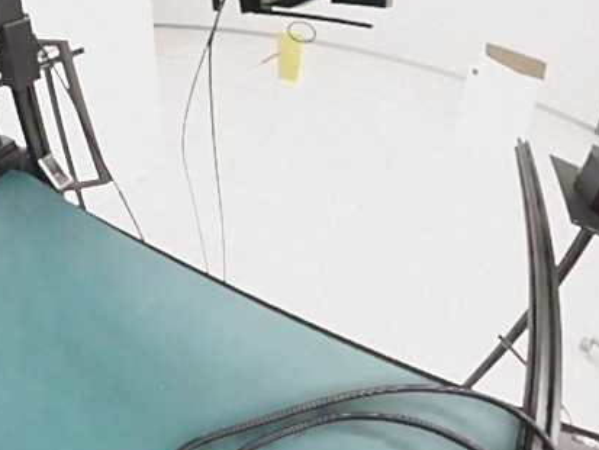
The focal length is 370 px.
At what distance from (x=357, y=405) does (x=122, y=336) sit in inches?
5.53

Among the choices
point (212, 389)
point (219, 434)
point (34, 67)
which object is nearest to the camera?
point (219, 434)

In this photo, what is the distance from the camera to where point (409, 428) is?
0.572 ft

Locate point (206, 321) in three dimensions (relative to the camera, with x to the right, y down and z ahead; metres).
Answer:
(-0.055, 0.059, 0.214)

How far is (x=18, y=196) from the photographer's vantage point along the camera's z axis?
27.6 cm

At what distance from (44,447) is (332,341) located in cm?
17.3

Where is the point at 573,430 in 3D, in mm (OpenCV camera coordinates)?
(187, 132, 174)

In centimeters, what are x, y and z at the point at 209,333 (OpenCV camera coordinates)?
(-5.1, 6.4, 20.8)

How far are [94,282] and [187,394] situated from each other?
10.6 cm

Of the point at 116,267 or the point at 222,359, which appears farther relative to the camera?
the point at 116,267

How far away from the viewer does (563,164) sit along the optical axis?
39.8cm

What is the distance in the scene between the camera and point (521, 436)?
0.165 m

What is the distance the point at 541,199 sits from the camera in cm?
33.2

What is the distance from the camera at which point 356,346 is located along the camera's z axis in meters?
0.219

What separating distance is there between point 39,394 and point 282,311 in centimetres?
15.7

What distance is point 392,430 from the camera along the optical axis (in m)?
0.173

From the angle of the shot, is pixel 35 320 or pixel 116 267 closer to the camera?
pixel 35 320

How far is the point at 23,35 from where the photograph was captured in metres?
0.215

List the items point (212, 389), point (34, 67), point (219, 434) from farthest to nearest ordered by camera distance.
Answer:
point (34, 67) > point (212, 389) > point (219, 434)

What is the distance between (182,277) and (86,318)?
2.74 inches

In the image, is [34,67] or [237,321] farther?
[34,67]

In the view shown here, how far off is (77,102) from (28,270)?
0.753 feet

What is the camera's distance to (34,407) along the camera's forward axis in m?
0.148
